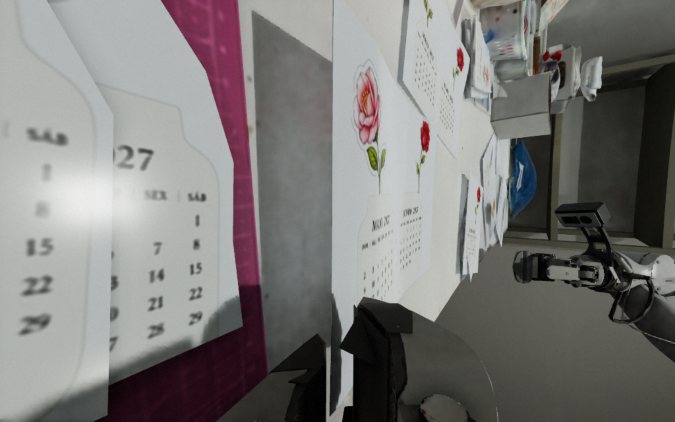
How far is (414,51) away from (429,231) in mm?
161

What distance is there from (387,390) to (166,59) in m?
0.10

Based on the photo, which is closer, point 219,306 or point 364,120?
point 219,306

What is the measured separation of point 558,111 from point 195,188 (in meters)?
1.28

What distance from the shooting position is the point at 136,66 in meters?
0.06

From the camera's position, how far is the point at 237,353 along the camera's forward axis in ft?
0.31

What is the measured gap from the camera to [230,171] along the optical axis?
0.08 metres

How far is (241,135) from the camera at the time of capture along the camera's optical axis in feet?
0.31

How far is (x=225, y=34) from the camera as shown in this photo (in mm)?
87

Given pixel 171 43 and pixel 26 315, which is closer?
pixel 26 315

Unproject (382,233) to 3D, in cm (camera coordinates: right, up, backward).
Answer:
(2.4, -1.2, -14.2)

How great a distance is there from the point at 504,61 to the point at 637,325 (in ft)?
1.86

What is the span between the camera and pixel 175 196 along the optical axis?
0.227 ft

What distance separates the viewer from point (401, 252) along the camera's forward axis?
0.20 metres

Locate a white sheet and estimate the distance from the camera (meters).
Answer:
[375,238], 0.127 meters

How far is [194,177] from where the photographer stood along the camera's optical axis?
0.07m

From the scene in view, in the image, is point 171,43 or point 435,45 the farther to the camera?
point 435,45

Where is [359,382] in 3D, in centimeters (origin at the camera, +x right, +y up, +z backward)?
(0.6, -4.8, -7.5)
